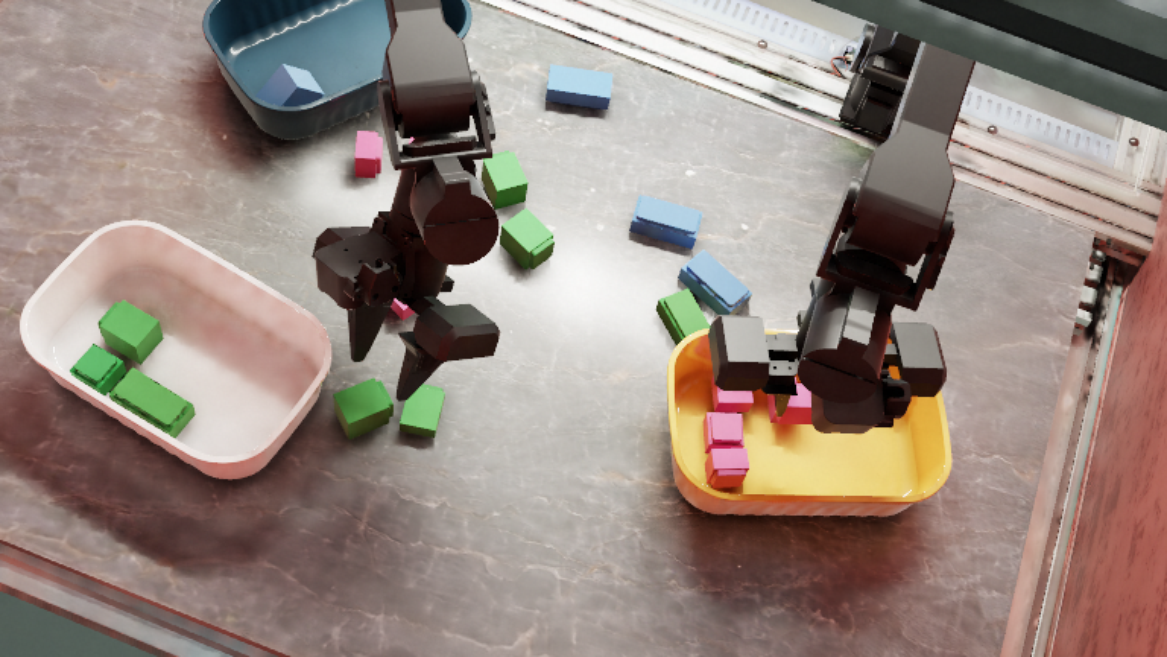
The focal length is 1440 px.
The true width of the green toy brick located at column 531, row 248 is 5 cm.
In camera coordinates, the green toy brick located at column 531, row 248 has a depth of 133 cm.
